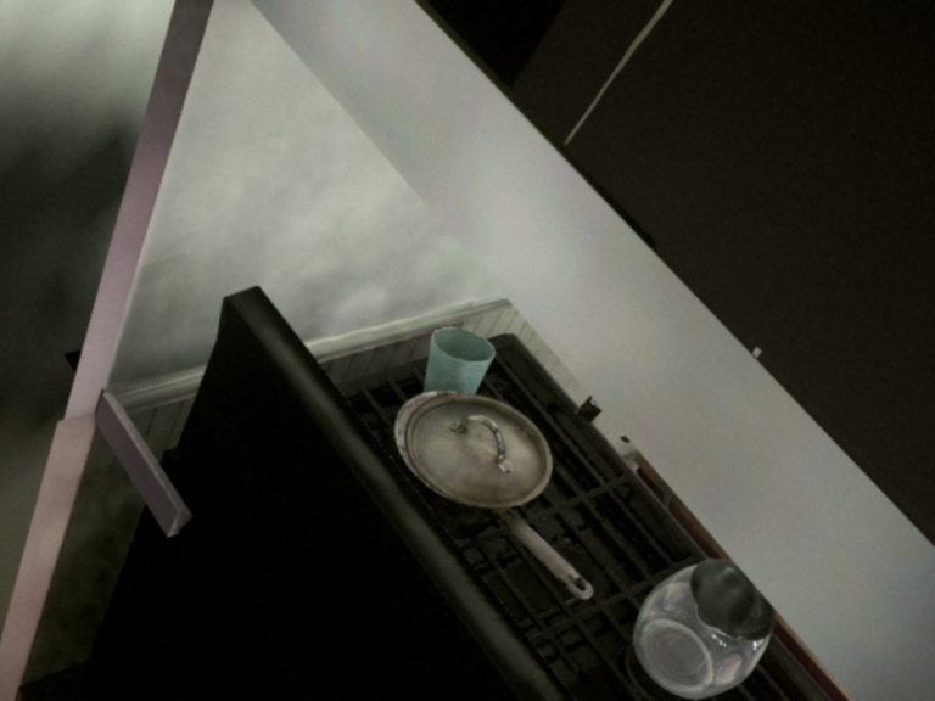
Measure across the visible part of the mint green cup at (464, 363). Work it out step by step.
Physical span ≈ 8.1 cm
Endpoints: (428, 358), (488, 367)
Span in the image = √((488 - 428)² + (367 - 358)²) = 61 px
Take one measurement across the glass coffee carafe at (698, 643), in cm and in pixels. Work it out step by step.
Physical span ≈ 14.7 cm
Endpoints: (649, 595), (739, 683)
Span in the image = √((739 - 649)² + (683 - 595)²) = 126 px
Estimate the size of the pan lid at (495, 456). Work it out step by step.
Physical span ≈ 19.6 cm
Endpoints: (405, 426), (551, 475)
Span in the image = √((551 - 405)² + (475 - 426)²) = 154 px
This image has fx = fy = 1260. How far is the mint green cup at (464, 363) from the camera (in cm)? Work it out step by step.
Distance = focal length · physical span / span in the image = 1260 · 8.1 / 61 = 167.3 cm
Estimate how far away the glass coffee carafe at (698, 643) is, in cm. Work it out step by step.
Distance = focal length · physical span / span in the image = 1260 · 14.7 / 126 = 147.0 cm
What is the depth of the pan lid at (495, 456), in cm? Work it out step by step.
Distance = focal length · physical span / span in the image = 1260 · 19.6 / 154 = 160.4 cm
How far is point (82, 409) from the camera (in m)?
1.64
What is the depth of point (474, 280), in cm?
196.5
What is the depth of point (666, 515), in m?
1.80
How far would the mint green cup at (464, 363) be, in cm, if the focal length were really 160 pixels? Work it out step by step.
Distance = focal length · physical span / span in the image = 160 · 8.1 / 61 = 21.2 cm
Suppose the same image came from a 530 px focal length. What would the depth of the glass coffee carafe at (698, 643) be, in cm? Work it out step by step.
Distance = focal length · physical span / span in the image = 530 · 14.7 / 126 = 61.8 cm
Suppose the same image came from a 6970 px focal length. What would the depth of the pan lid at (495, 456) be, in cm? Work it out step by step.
Distance = focal length · physical span / span in the image = 6970 · 19.6 / 154 = 887.1 cm
